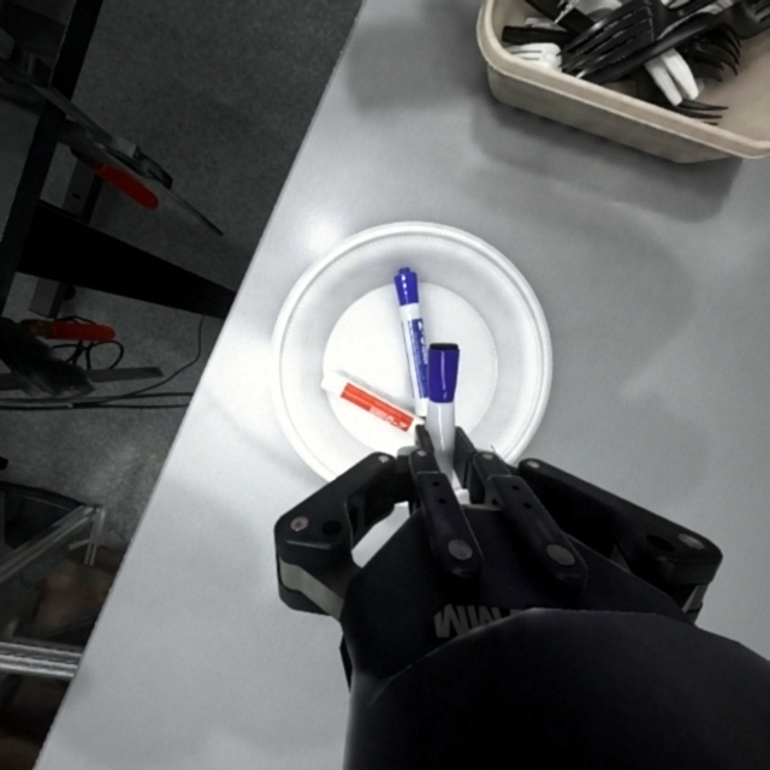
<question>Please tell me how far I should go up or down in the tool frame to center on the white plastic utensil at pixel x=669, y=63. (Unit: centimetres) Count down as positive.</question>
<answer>-25.3</answer>
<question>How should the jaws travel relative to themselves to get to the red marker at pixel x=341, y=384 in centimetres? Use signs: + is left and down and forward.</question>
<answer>+7.1, -2.3, +5.1</answer>
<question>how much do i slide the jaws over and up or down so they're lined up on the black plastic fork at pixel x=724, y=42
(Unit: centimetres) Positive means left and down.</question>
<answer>-20.6, -26.6</answer>
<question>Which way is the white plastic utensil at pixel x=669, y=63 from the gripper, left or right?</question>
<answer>right</answer>
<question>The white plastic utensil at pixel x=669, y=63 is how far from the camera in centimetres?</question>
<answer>18.7</answer>
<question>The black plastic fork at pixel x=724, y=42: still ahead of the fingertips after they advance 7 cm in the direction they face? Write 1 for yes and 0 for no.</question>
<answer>1</answer>
